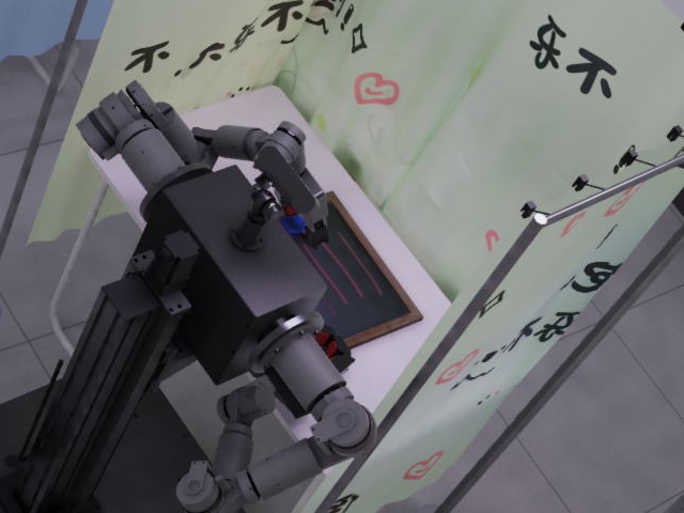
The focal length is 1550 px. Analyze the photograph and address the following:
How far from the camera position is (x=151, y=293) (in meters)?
2.850

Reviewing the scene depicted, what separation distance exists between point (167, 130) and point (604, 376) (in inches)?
83.92

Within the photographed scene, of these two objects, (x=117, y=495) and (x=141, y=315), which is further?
(x=117, y=495)

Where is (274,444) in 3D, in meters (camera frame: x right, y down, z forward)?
(-0.186, 0.515, 4.249)

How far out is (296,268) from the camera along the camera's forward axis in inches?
115.76

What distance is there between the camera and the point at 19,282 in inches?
167.77

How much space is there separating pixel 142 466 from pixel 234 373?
2.198 ft

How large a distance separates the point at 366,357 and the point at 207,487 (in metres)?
0.795

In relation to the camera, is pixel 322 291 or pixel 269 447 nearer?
pixel 322 291

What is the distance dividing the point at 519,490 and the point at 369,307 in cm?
107.7

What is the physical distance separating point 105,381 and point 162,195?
37.5 cm

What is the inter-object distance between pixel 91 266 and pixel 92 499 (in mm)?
1063

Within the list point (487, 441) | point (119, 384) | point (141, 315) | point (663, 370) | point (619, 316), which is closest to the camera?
point (141, 315)

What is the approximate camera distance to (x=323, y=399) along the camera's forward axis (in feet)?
9.392

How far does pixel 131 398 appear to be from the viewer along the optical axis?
3045 millimetres

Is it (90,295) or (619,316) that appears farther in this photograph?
(90,295)

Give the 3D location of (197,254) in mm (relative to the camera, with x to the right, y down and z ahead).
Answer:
(-261, -3, 2789)

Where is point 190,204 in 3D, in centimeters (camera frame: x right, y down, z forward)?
(-28.7, -9.8, 293.9)

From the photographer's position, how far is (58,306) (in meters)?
4.157

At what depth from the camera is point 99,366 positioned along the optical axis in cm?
291.6

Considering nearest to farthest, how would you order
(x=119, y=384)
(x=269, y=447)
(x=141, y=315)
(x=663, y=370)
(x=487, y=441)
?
(x=141, y=315) → (x=119, y=384) → (x=269, y=447) → (x=487, y=441) → (x=663, y=370)

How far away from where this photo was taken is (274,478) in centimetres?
289.8

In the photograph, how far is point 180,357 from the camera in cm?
301.8
